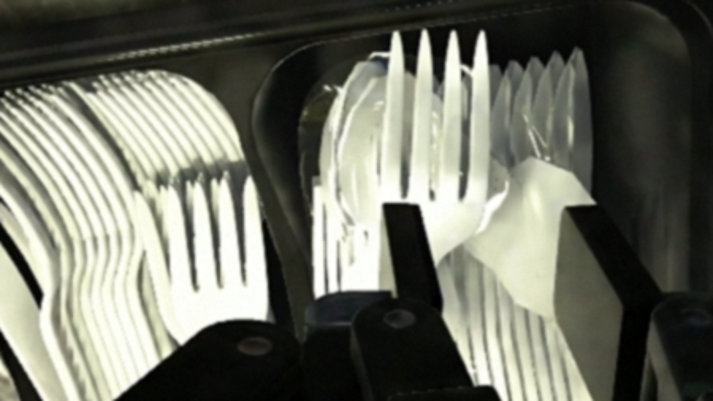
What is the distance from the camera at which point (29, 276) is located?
31.3 cm

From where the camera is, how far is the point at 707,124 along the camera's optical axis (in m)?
0.230

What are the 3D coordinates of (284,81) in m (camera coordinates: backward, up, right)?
(-0.286, 0.035, -0.021)

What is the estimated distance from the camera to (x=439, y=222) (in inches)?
9.47

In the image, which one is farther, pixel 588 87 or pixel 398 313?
pixel 588 87

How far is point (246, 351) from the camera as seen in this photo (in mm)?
116

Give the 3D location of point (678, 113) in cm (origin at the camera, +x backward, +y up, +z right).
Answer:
(-23.7, 2.1, 7.9)

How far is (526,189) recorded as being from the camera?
25.2 centimetres

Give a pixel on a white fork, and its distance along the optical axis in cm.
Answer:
(446,221), 24.0 cm

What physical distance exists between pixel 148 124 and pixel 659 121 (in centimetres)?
13.7

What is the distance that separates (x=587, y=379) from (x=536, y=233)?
0.104 m

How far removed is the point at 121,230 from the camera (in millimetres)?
273

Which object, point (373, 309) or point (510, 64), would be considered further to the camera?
point (510, 64)

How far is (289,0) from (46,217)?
3.45 inches

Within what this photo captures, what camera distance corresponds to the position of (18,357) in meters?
0.292

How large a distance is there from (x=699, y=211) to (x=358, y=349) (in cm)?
15.0

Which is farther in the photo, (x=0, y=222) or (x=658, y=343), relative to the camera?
(x=0, y=222)

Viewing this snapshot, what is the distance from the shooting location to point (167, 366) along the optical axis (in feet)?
0.369
